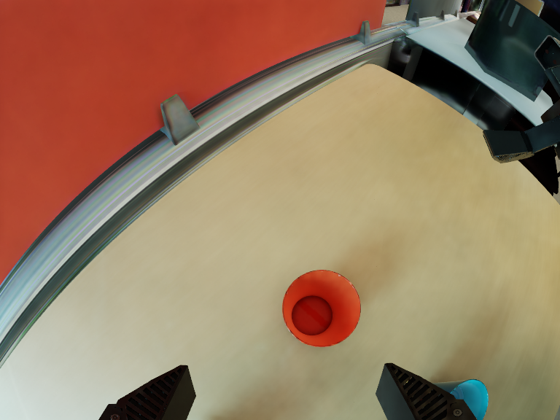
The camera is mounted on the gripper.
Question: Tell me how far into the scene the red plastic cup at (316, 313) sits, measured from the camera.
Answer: Roughly 289 millimetres from the viewpoint.

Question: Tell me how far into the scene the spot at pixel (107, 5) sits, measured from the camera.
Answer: Roughly 161 millimetres from the viewpoint.

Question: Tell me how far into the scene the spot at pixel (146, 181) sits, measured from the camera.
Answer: Roughly 357 millimetres from the viewpoint.

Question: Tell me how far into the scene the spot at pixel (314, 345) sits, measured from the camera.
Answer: Roughly 200 millimetres from the viewpoint.

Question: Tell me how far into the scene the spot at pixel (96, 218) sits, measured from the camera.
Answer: Roughly 307 millimetres from the viewpoint.

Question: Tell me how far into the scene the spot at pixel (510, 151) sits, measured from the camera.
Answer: Roughly 159 millimetres from the viewpoint.

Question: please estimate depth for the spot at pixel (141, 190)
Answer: Around 358 millimetres.

